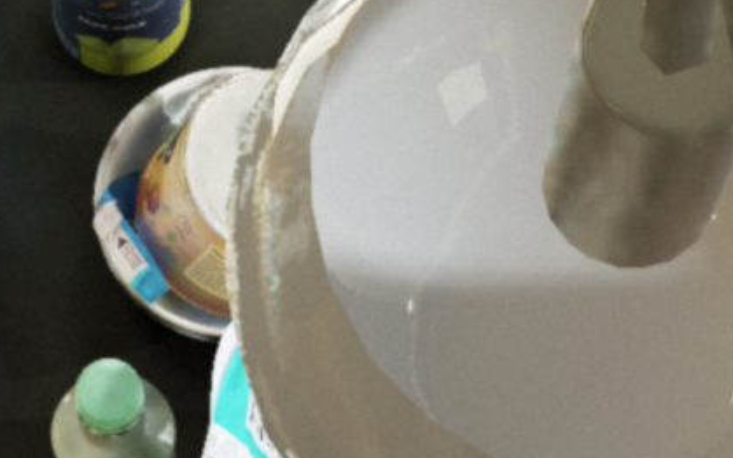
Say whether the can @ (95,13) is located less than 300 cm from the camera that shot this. yes
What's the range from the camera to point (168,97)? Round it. around 166 cm
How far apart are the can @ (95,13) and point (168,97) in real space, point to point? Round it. around 5 cm
